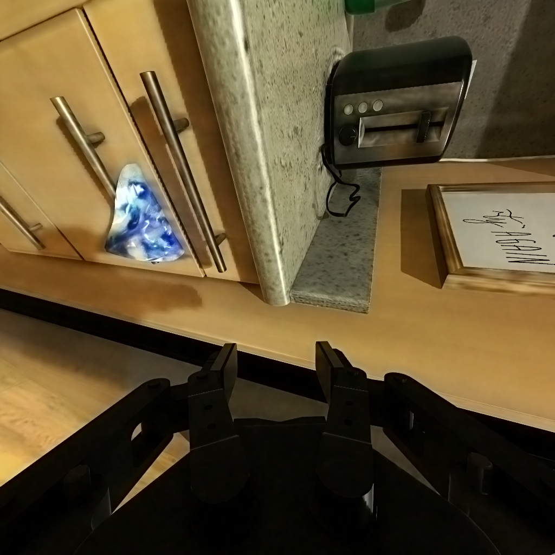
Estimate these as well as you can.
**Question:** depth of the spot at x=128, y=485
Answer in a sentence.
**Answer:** Its depth is about 7.7 cm.

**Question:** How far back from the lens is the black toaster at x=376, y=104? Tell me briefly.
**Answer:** 33.9 cm from the camera.

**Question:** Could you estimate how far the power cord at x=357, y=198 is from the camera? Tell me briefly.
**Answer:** Looks like 30.6 cm.

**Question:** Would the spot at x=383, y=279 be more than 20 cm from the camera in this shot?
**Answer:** Yes

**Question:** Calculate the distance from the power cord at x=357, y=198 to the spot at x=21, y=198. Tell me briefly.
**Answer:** ~57.0 cm

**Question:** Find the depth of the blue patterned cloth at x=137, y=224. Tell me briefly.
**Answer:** Close to 30.5 cm.

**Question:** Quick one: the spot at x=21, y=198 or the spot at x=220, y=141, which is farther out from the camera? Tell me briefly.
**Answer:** Probably the spot at x=21, y=198.

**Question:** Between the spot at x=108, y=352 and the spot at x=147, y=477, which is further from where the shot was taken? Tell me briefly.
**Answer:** The spot at x=147, y=477, by depth.

